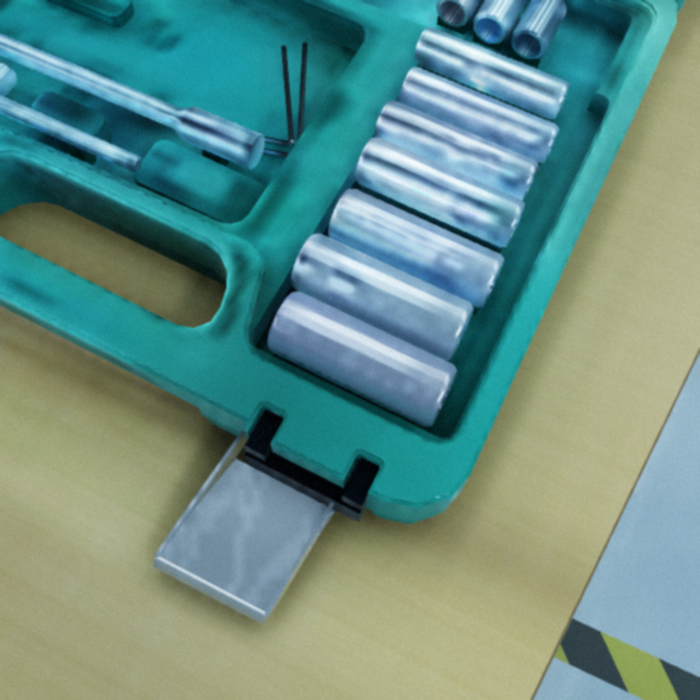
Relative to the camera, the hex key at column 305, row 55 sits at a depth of 27.6 cm.
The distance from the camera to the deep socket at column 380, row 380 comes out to 20.8 cm.
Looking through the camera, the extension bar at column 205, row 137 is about 24.4 cm away.
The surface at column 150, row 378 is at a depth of 21.9 cm.
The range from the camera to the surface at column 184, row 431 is 23.4 cm.
